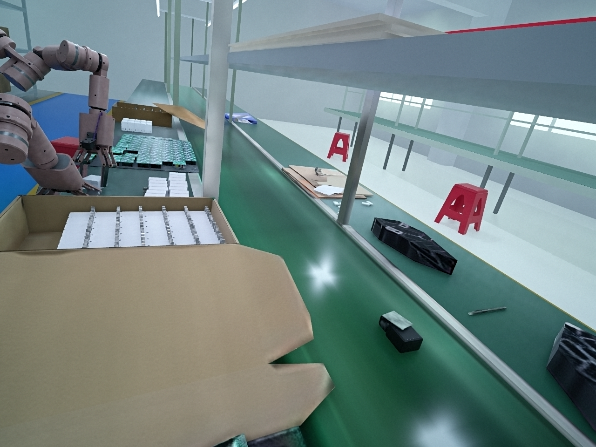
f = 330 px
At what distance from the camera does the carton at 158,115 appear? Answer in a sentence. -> From the lens, the carton at 158,115 is about 203.2 cm away.
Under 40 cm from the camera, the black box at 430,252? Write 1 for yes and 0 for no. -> 0
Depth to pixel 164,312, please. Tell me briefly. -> The camera depth at pixel 164,312 is 48.5 cm.
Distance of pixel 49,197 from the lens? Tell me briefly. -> The camera sees pixel 49,197 at a depth of 69.4 cm.
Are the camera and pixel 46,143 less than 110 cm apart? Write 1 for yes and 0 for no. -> 1
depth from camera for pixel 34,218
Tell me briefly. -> Along the camera's viewing axis, pixel 34,218 is 69.6 cm out.
